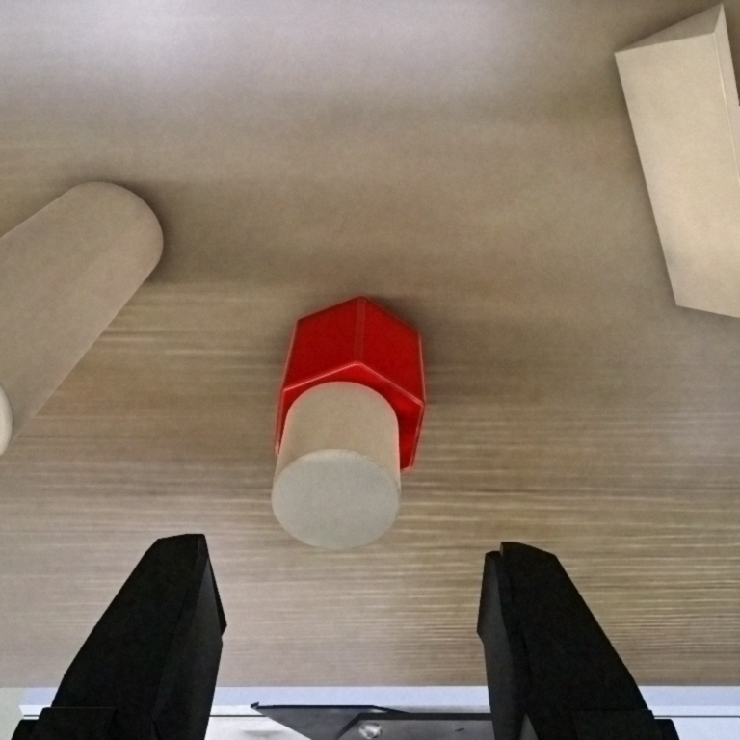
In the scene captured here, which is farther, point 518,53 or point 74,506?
point 74,506

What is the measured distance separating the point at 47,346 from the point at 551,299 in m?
0.138

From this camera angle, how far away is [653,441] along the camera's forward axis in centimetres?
22.7

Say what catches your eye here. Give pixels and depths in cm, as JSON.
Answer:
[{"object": "red hexagonal block", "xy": [350, 328], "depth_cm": 18.3}, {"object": "short wooden cylinder", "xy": [333, 459], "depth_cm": 14.5}]

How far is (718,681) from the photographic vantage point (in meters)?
0.291

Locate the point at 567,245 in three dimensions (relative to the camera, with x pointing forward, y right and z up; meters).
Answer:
(0.193, 0.056, 0.036)

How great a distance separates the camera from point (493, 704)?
0.382ft

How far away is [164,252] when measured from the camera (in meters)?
0.195

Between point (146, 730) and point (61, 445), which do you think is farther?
point (61, 445)

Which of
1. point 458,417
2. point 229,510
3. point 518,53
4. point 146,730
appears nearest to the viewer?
point 146,730

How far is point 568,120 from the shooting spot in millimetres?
176

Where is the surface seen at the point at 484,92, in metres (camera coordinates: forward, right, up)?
(0.173, 0.029, 0.071)

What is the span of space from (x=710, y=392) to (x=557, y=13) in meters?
0.126

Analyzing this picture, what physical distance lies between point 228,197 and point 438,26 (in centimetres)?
7.0

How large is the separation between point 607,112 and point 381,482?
112 mm

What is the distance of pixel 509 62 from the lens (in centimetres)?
16.9

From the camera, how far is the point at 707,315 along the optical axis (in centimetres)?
20.4

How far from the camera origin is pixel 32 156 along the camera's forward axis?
181 millimetres
